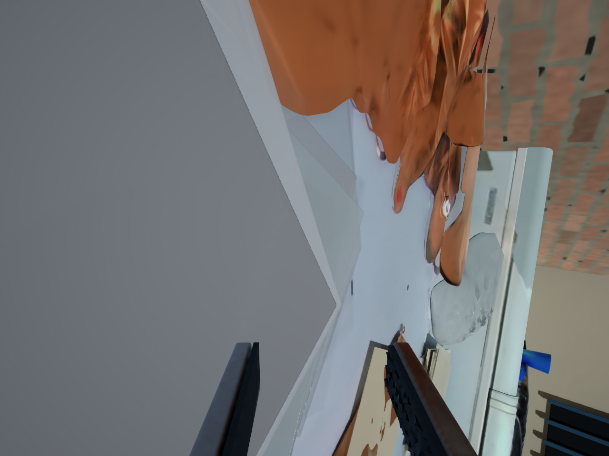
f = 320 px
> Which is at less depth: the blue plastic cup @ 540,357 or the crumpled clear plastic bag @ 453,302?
The crumpled clear plastic bag
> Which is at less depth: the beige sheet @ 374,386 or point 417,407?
Point 417,407
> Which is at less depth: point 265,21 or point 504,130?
Point 265,21
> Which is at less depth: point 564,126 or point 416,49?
Point 416,49
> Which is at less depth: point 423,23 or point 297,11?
Point 297,11
